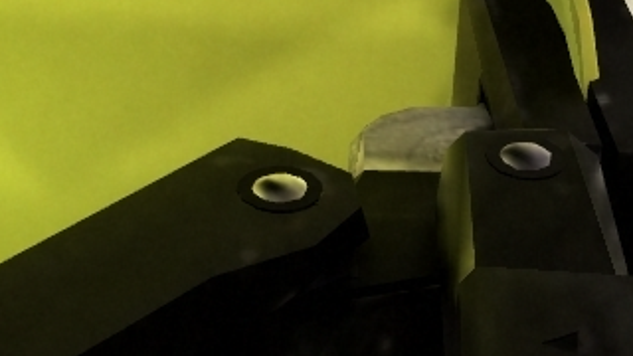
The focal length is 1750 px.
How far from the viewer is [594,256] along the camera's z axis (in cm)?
11.5

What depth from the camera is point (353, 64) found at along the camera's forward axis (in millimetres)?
198

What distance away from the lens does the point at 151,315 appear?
0.353 feet

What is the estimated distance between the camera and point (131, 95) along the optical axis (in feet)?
0.669

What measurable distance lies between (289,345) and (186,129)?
8.8 centimetres

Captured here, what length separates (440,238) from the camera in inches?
4.87

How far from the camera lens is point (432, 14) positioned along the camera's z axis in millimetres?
193

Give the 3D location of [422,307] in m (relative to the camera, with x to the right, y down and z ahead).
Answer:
(0.007, 0.009, 0.123)

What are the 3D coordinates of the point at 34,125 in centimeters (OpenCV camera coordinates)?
(-3.4, -0.6, 20.8)

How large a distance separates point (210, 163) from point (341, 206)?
1.0 centimetres

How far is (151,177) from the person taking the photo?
20.8 centimetres

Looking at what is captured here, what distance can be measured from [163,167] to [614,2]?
0.067 m

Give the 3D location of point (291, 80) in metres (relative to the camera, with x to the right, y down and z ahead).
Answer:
(-0.003, -0.011, 0.200)

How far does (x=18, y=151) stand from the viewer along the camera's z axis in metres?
0.210

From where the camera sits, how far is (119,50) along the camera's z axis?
20.1cm
